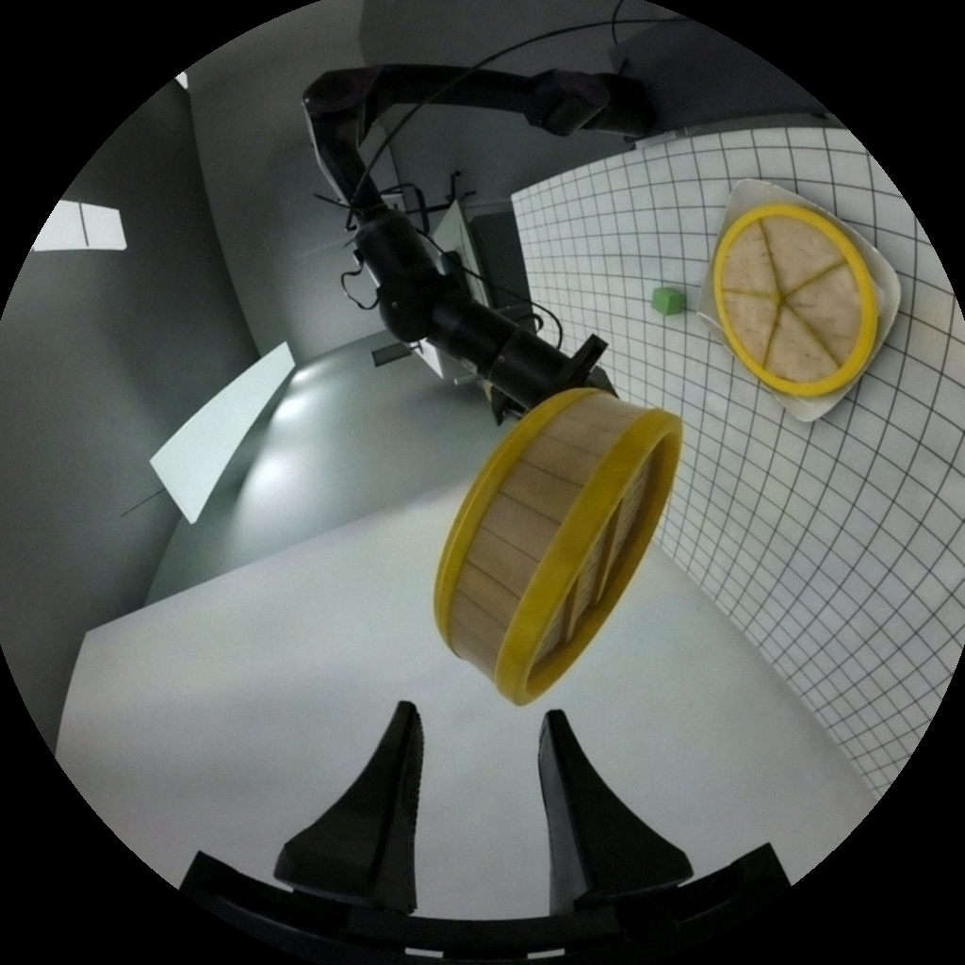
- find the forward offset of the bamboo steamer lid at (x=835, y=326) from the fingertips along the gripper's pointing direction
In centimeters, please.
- 14.3 cm in the pointing direction.
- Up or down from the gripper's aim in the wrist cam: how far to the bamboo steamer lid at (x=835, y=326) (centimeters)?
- 21.3 cm up in the tool frame.
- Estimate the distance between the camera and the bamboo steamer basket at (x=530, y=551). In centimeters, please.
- I'd say 14.6 cm.
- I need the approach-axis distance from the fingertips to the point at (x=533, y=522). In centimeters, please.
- Roughly 6.1 cm ahead of the tips.
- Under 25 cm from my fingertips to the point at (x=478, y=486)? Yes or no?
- Yes.
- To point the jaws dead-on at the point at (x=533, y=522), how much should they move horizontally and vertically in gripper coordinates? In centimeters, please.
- Go 2.2 cm right and 5.6 cm up.
